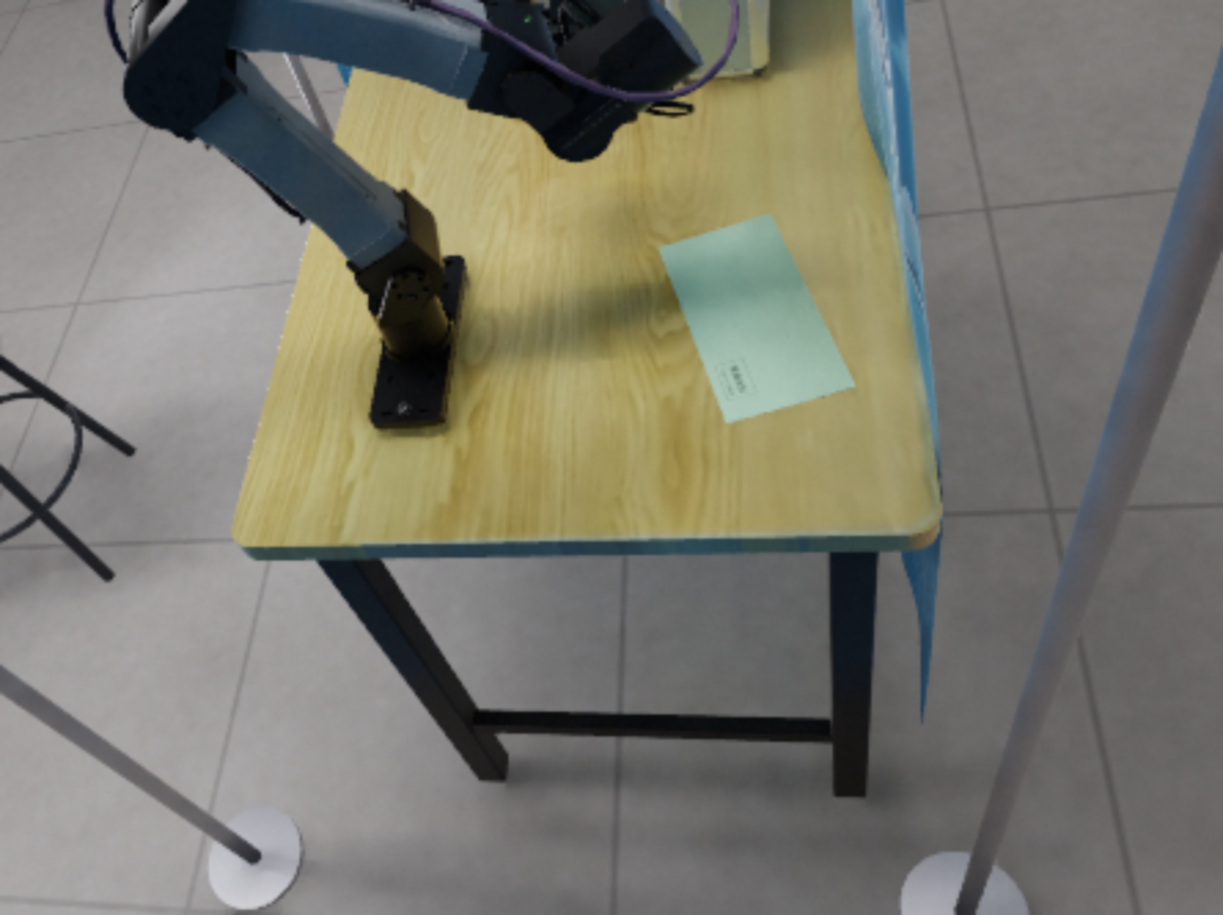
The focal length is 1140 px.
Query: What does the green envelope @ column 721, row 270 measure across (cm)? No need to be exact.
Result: 11
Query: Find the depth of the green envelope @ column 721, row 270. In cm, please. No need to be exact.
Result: 105
